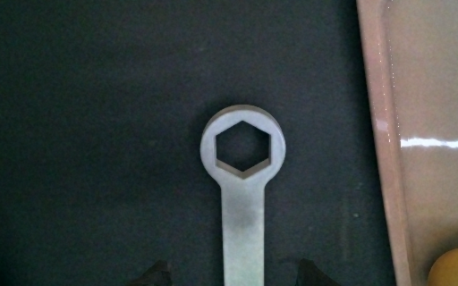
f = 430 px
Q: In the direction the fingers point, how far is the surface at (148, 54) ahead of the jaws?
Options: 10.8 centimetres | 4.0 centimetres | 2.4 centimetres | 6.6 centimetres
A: 4.0 centimetres
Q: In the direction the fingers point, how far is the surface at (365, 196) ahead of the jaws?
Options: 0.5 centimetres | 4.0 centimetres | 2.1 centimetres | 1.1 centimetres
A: 4.0 centimetres
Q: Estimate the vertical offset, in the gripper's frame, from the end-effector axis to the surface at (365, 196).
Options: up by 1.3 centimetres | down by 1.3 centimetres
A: up by 1.3 centimetres
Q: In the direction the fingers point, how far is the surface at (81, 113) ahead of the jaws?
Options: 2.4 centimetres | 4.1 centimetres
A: 4.1 centimetres
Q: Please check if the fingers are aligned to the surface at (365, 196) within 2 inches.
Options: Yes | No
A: No
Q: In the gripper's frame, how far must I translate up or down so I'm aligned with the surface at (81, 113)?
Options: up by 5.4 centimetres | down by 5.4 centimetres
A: up by 5.4 centimetres
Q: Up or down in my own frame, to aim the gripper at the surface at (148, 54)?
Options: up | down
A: up
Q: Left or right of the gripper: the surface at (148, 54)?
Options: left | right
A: left
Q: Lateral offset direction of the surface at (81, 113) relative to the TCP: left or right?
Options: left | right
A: left
